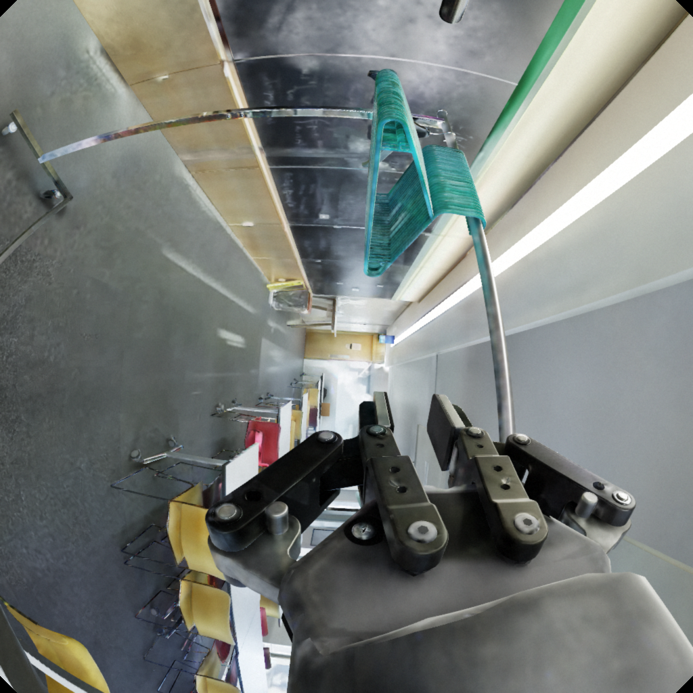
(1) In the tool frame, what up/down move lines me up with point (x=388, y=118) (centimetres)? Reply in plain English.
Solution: The up/down offset of point (x=388, y=118) from the tool axis, in the tool frame, is 28 cm up.
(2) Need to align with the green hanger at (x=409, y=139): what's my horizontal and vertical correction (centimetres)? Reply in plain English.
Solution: The offset is 6 cm to the right and 26 cm up.
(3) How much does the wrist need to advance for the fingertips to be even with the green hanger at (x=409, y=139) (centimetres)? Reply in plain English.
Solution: That'd be 34 cm.
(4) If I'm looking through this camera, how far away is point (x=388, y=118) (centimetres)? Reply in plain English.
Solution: I'd say 39 cm.
